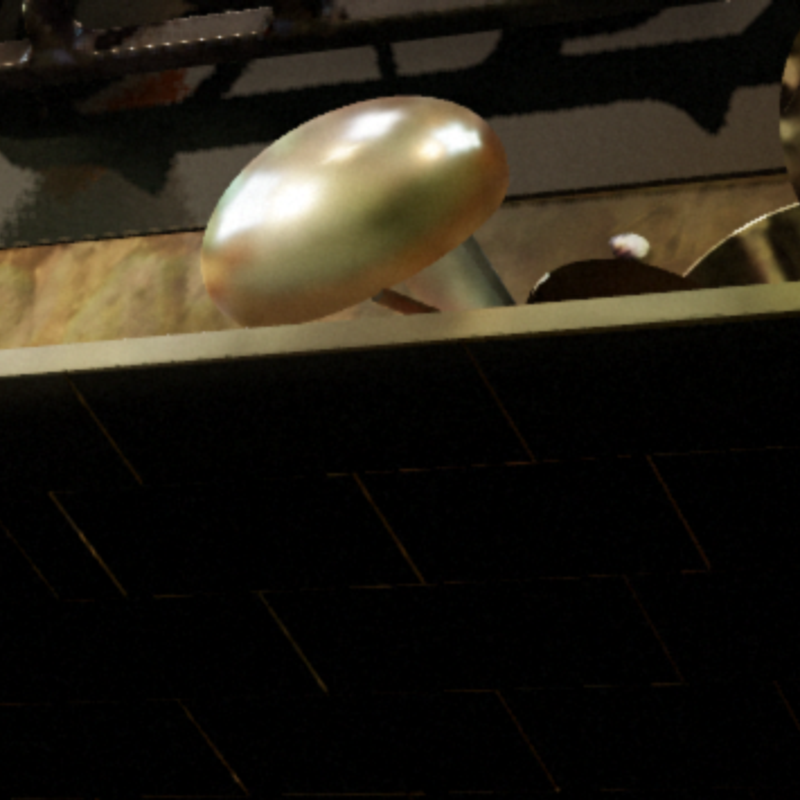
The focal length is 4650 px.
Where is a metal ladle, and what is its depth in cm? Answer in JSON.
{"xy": [404, 183], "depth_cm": 118.4}
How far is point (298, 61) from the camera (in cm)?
168.9
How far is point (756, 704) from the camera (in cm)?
124.3
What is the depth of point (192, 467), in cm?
122.3
